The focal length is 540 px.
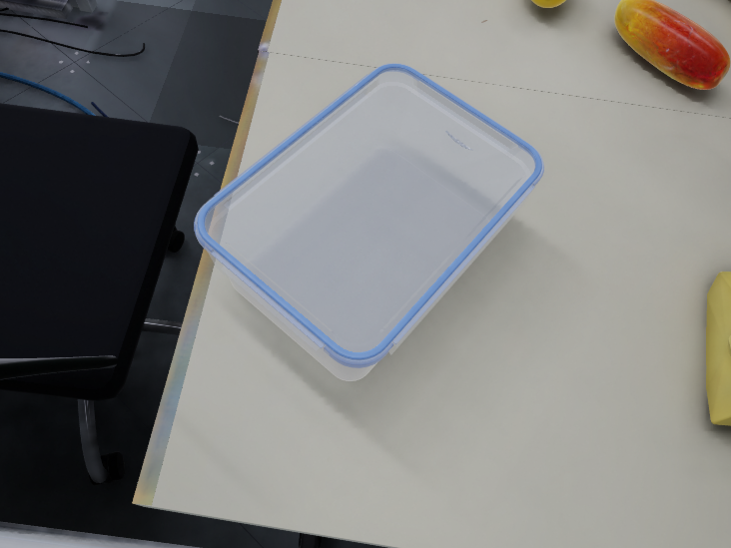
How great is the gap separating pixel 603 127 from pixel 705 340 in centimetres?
20.0

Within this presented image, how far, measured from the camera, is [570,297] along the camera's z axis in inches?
15.56

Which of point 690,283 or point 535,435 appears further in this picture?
point 690,283

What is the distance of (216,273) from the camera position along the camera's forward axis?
0.38 m

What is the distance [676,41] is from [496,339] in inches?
12.92

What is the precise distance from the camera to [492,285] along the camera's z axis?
1.295ft

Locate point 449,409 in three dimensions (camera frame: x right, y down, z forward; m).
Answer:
(0.054, 0.087, 0.350)

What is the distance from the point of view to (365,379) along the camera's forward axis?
35.5 centimetres

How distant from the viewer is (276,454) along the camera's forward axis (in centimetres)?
32.9

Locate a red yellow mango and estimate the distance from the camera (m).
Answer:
[682,38], 0.478 m

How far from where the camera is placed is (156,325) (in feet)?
3.37

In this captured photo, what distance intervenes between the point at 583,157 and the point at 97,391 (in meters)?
0.59

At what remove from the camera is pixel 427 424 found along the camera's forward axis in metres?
0.34

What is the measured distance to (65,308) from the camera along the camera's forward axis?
685 millimetres

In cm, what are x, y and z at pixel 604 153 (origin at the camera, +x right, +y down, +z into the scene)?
(20.3, -10.3, 46.2)

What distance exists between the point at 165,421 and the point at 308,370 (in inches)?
3.62

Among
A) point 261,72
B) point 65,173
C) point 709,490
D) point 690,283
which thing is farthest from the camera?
point 65,173
